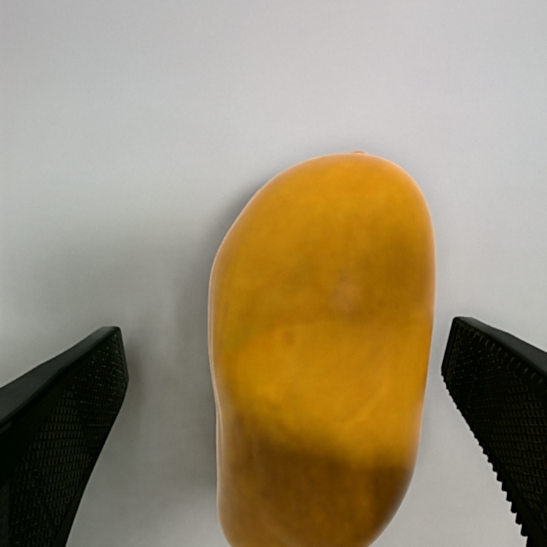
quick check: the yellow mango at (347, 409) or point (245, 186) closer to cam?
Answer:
The yellow mango at (347, 409)
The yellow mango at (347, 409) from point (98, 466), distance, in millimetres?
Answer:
116 millimetres
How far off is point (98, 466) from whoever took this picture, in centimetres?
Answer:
15 centimetres
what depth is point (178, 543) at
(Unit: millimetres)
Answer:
155 millimetres
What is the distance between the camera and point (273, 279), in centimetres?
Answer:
8 centimetres
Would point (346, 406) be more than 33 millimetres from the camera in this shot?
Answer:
Yes
